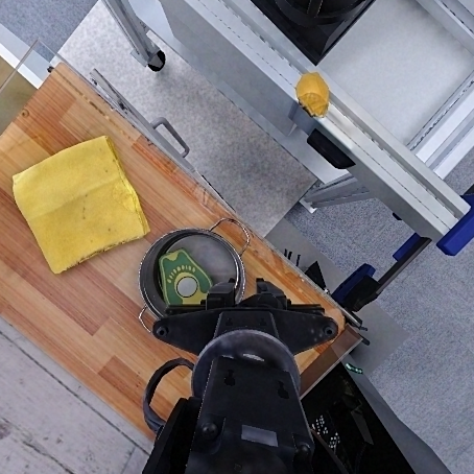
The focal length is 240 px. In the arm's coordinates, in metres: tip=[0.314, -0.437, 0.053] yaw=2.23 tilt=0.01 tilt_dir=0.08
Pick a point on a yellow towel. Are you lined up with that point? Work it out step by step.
Yellow towel: at (70, 199)
Going straight down, the gripper lands at: (245, 284)
Gap right in the picture ≈ -0.178 m
Gap up in the picture ≈ 0.081 m
Picture right, in the arm's axes = (cos(yaw), sin(yaw)) = (cos(2.23), sin(2.23)) = (-0.612, 0.790)
Picture up, in the arm's axes = (-sin(yaw), cos(yaw)) = (-0.790, -0.612)
Move = gap right · picture right + gap up · picture up = -0.178 · (-0.612, 0.790) + 0.081 · (-0.790, -0.612) = (0.045, -0.190) m
Goal = tip + move = (0.314, -0.437) + (0.045, -0.190) = (0.359, -0.627) m
Length of the move = √(0.045² + (-0.190)²) = 0.195 m
Lined up (within 0.02 m)? 0.195 ≥ 0.02, so no
